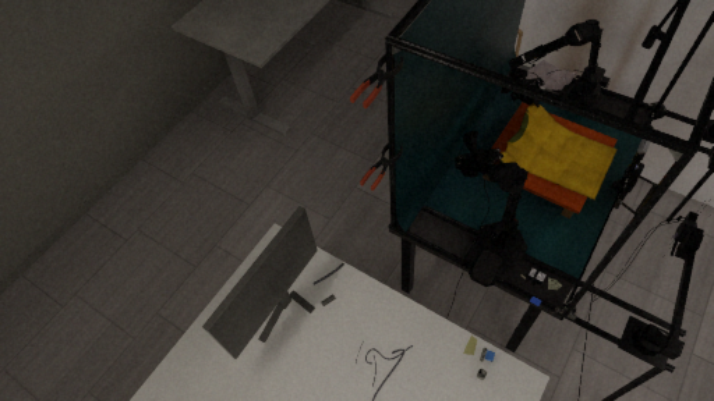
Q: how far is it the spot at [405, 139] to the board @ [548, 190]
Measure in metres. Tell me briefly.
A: Estimated: 0.74 m.
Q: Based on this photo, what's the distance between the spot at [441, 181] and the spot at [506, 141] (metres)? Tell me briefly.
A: Somewhere around 0.34 m.
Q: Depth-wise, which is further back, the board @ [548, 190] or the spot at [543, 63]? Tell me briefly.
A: That's the spot at [543, 63].
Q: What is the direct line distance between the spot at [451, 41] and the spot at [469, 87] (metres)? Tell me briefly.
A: It comes to 0.50 m.
